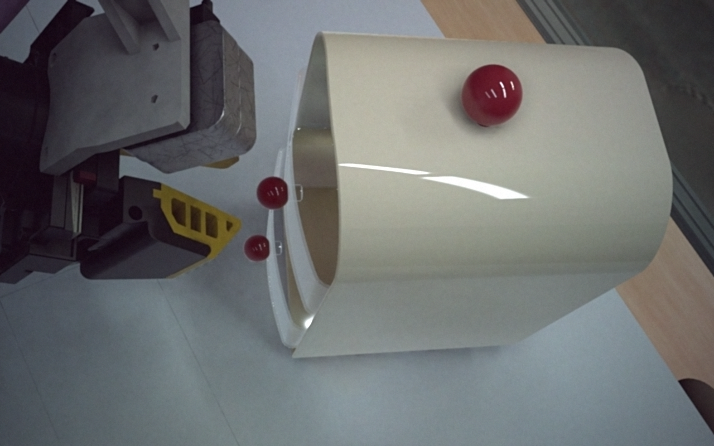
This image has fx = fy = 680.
Compare the depth of the cream dome topped box at pixel (423,248) and pixel (44,148). Which is farther?

the cream dome topped box at pixel (423,248)

What depth would a depth sensor at the camera report for pixel (191,217), in centimeters?

about 30.2 cm

What's the additional depth of pixel (591,114) compared with pixel (58,264), in centimeters?

about 4.4 cm

